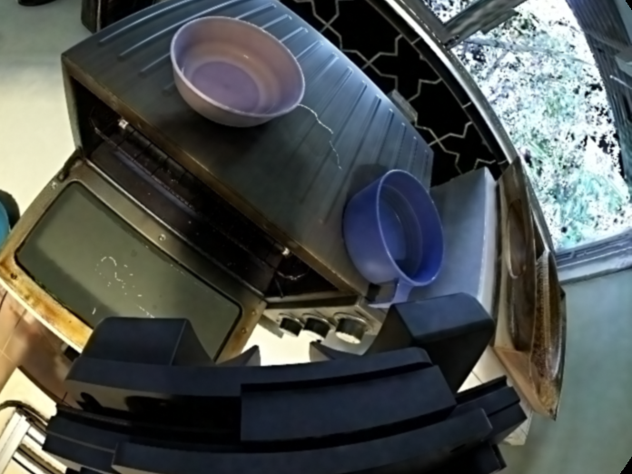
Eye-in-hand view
**Is the robot's tool lined up with the blue cup at pixel column 377, row 225, allowing 1.4 inches of error? Reply YES or NO.**
NO

**Is the robot's tool lined up with the bowl at pixel column 232, row 74, allowing 2 inches of error? Reply YES or NO.**
NO

**Please estimate how far the blue cup at pixel column 377, row 225 lies ahead of the gripper tips along its pointing axis. (Unit: inches) Tell me briefly.**
The blue cup at pixel column 377, row 225: 3.2 inches.

**Which way must you shift to be aligned with point column 88, row 57: left or right? Tell me briefly.**
Should be left.

**how far till the fingertips are even with the bowl at pixel column 232, row 74
(Unit: inches) Tell me briefly.**
6.8 inches forward.

**In which lateral direction, left or right, does point column 1, row 223 sit relative to the gripper? Tell me briefly.**
My answer: left.

**What's the depth of point column 88, row 57 in this frame (inches)? Answer in a sentence.**
Point column 88, row 57 sits about 6.6 inches away.

**If the end effector travels 4 inches straight along where it's pointed, does it stop short of point column 278, row 50? Reply YES or NO.**
YES

